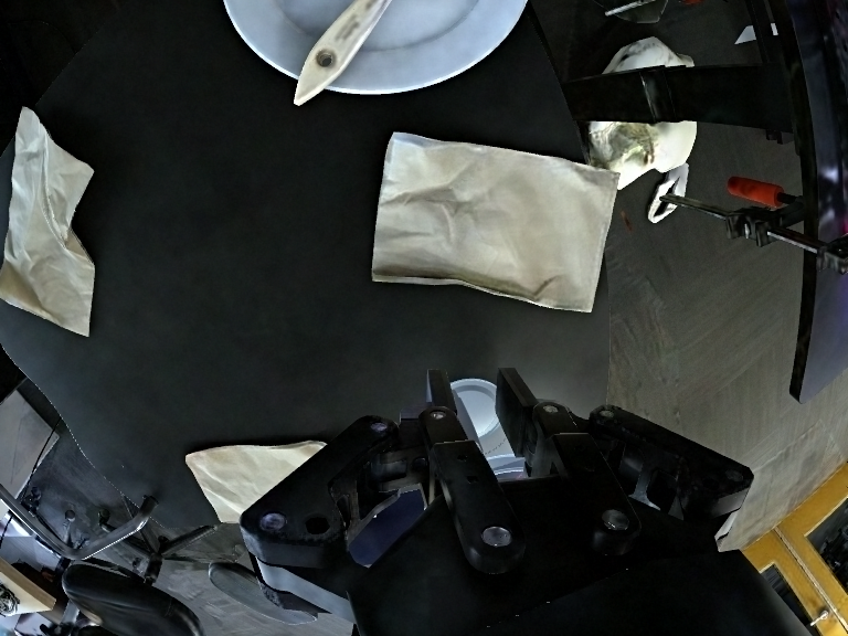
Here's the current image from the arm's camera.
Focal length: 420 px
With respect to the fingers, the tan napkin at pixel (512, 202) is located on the right.
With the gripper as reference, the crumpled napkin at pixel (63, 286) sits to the left.
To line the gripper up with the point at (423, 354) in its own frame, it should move 11mm to the left and 34mm down.
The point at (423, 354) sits 133mm from the gripper's fingertips.
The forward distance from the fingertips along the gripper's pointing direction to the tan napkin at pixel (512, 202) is 111mm.
